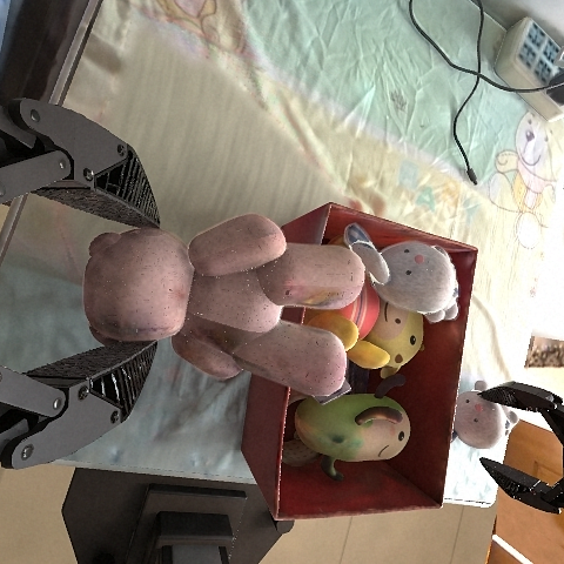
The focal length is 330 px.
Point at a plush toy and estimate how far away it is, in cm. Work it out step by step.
Location: (394, 274)
Endpoints: (392, 306), (410, 239)
Apparent size = √((410 − 392)² + (306 − 239)²) = 69 px
True size ≈ 7.0 cm
Depth = focal length × true size ÷ apparent size = 330 × 7.0 ÷ 69 = 33.5 cm
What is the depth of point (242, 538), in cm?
88.5
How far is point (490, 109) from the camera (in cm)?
54.6
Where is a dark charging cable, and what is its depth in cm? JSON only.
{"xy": [474, 179], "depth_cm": 52.3}
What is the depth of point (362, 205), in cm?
46.2
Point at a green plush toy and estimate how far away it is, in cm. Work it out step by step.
Location: (382, 431)
Endpoints: (305, 445), (407, 416)
Apparent size = √((407 − 305)² + (445 − 416)²) = 106 px
True size ≈ 12.0 cm
Depth = focal length × true size ÷ apparent size = 330 × 12.0 ÷ 106 = 37.4 cm
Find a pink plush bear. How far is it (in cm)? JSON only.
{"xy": [138, 290], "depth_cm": 15.8}
